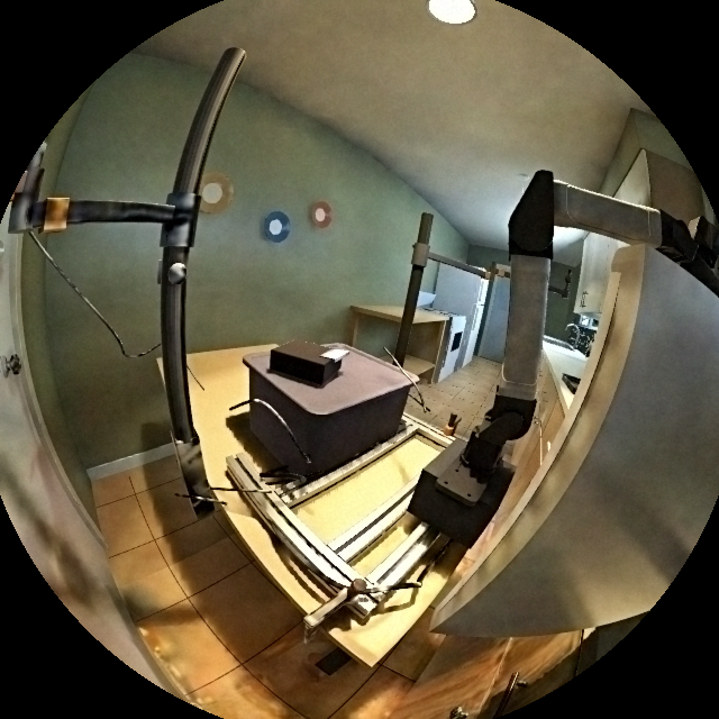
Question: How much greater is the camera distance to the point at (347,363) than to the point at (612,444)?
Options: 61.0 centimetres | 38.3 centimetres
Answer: 61.0 centimetres

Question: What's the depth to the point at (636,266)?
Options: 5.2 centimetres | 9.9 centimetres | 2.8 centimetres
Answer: 5.2 centimetres

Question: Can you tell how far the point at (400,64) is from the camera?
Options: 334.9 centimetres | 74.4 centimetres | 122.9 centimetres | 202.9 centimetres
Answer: 74.4 centimetres

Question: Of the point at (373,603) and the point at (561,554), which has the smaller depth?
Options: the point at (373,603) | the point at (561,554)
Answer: the point at (561,554)

